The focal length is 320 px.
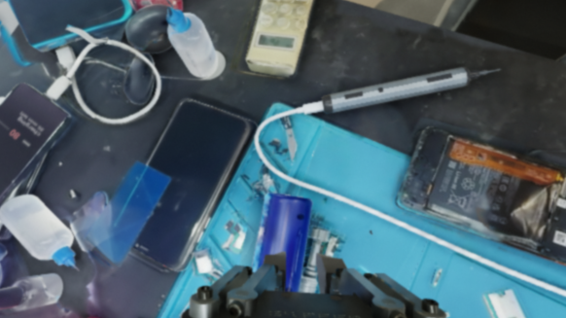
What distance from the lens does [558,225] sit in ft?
0.826

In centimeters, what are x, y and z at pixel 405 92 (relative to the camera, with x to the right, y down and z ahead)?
(10.8, -5.8, 28.8)

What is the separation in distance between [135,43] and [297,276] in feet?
0.910

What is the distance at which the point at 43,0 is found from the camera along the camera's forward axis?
0.332 metres

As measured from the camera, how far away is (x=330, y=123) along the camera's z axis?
0.303 meters

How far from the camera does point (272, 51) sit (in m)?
0.308

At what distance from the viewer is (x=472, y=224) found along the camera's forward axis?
25.9cm

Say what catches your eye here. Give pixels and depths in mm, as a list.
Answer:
- open black phone (537, 218): 256 mm
- grey electric screwdriver (426, 87): 286 mm
- blue film sheet (137, 185): 300 mm
- cream handheld gadget (292, 7): 318 mm

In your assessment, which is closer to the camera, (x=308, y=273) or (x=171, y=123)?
(x=308, y=273)

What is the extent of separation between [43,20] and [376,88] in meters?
0.341

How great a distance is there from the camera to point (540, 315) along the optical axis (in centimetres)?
24.7

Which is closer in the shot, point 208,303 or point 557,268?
point 208,303

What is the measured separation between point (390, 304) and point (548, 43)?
0.538 metres

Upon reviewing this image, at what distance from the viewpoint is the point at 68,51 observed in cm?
33.7

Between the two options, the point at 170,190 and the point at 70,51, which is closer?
the point at 170,190

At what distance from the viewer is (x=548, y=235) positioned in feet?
0.823

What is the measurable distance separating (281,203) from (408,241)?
112 mm

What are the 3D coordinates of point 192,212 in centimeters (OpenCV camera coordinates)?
(-8.2, 4.8, 29.0)
